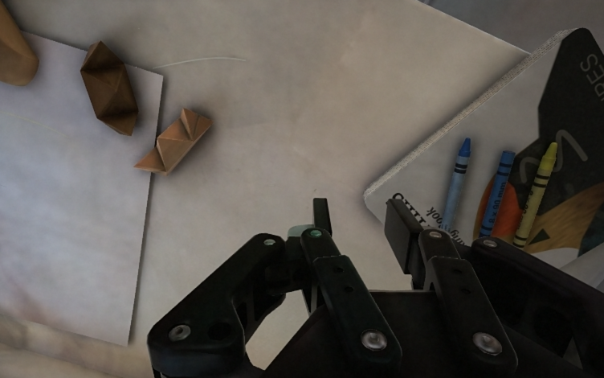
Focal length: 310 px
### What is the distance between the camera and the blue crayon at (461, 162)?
About 22.6 centimeters.

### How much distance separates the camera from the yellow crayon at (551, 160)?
About 22.3 centimeters.

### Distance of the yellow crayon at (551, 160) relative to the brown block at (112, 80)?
About 31.2 centimeters.

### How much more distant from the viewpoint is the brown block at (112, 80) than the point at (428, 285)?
About 11.2 centimeters.

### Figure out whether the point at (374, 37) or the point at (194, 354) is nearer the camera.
The point at (194, 354).

